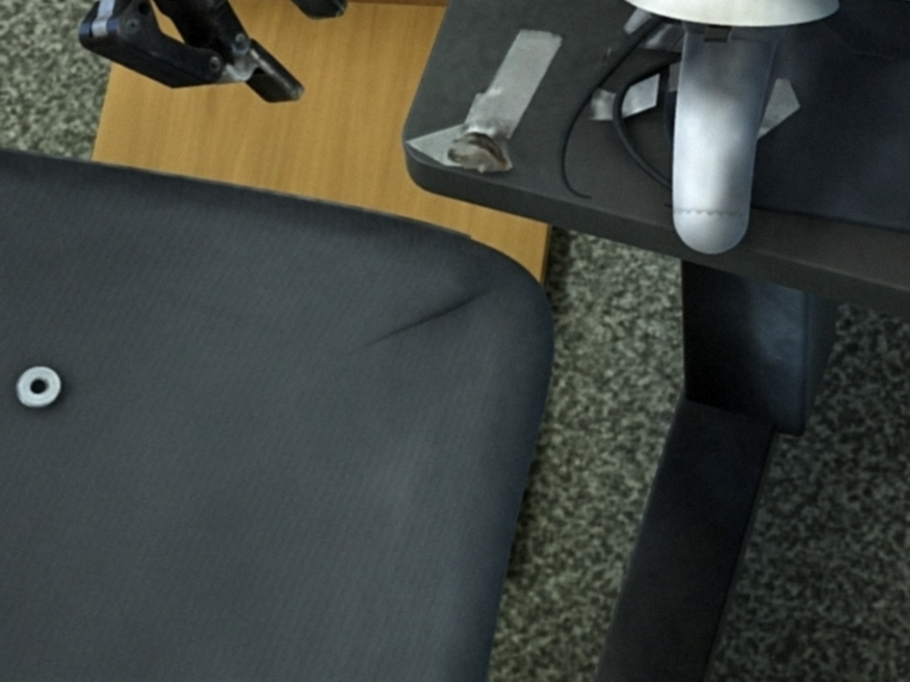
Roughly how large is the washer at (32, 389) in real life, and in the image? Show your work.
Physical size ≈ 2.0 cm
Endpoints: (17, 397), (58, 377)
Size in the image = √((58 − 17)² + (397 − 377)²) = 46 px
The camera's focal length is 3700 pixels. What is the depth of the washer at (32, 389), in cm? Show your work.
Depth = focal length × physical size ÷ size in the image = 3700 × 2.0 ÷ 46 = 160.9 cm
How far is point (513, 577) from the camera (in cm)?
238.6
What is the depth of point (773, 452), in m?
2.354
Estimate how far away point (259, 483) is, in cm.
159.5
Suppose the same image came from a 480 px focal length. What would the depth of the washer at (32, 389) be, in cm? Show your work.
Depth = focal length × physical size ÷ size in the image = 480 × 2.0 ÷ 46 = 20.9 cm
